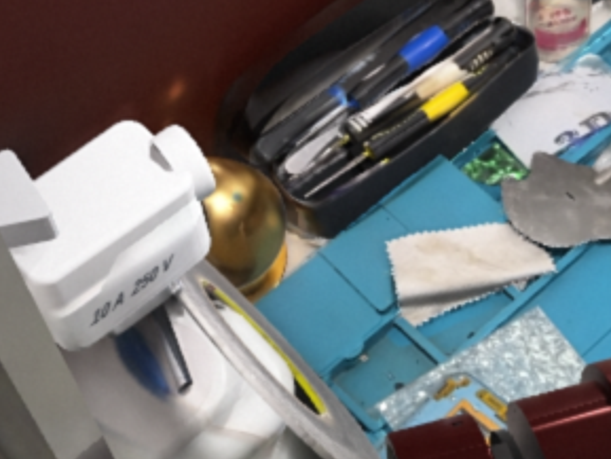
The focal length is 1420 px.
The overall length of the beige cleaning cloth at x=464, y=254 works out to 74 millimetres.
To grasp the beige cleaning cloth at x=464, y=254, the gripper must open about 35 millimetres.
